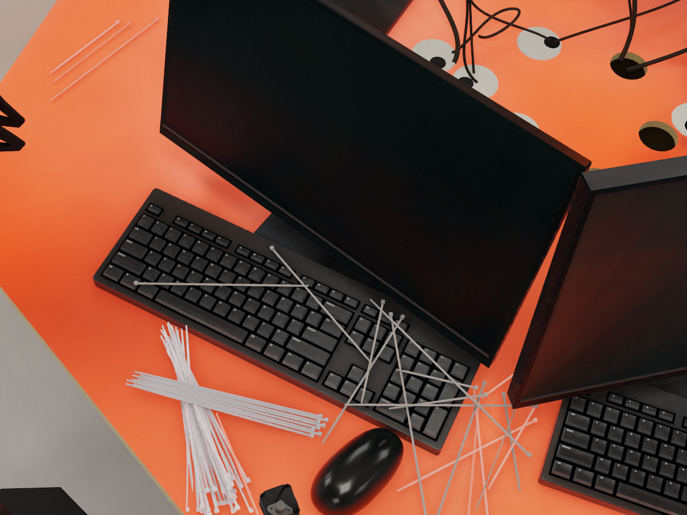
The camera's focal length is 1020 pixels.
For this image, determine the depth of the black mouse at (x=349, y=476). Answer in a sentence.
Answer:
The black mouse at (x=349, y=476) sits about 102 cm away.
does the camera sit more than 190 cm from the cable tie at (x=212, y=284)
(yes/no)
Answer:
No
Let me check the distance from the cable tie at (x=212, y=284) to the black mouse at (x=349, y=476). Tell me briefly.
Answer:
Around 27 cm, point to point.
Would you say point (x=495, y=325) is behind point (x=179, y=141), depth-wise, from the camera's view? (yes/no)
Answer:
No
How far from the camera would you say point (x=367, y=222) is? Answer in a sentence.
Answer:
The camera is 105 cm from point (x=367, y=222).
